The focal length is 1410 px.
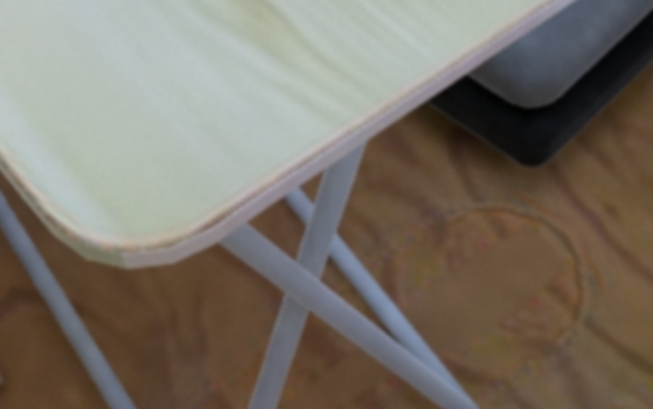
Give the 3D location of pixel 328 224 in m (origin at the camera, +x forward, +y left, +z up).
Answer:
(0.951, -0.001, -0.013)

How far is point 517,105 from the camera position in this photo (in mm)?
1371

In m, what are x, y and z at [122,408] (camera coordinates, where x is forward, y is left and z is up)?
(1.318, 0.190, -0.189)

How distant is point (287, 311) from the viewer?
39.90 inches

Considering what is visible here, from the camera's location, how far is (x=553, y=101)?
1.370m

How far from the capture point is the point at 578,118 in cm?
138.7

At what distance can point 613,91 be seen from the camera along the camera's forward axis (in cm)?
141.6

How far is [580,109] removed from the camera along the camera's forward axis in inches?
54.41

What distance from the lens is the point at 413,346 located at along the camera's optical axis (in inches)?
52.47

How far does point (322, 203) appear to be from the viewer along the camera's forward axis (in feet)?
3.086

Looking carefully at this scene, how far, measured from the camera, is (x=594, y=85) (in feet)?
4.551

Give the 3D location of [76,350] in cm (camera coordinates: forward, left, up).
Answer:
(136.4, 24.2, -14.1)
